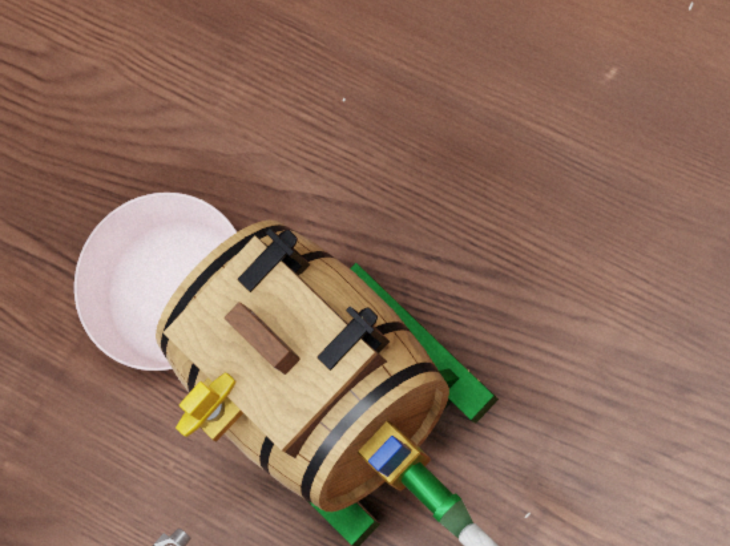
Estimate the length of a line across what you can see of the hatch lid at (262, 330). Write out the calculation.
Real size ~ 10.9 cm
Opposite edges: (211, 281), (333, 399)
Size in pixels = sqrt((333 - 211)**2 + (399 - 281)**2) = 170 px
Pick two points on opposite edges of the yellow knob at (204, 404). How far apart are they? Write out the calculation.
Real size ~ 4.7 cm
Opposite edges: (178, 431), (232, 377)
Size in pixels = sqrt((232 - 178)**2 + (431 - 377)**2) = 76 px
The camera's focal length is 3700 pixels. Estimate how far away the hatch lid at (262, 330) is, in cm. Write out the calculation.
Distance = focal length * real size / size in pixels = 3700 * 10.9 / 170 = 237.2 cm
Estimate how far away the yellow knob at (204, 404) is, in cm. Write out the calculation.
Distance = focal length * real size / size in pixels = 3700 * 4.7 / 76 = 228.8 cm
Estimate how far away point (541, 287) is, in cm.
241.2
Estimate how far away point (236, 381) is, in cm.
224.2
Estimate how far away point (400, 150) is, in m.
2.45
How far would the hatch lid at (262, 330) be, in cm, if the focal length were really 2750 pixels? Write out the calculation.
Distance = focal length * real size / size in pixels = 2750 * 10.9 / 170 = 176.3 cm
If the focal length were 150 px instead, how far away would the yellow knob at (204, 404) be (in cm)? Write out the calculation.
Distance = focal length * real size / size in pixels = 150 * 4.7 / 76 = 9.3 cm
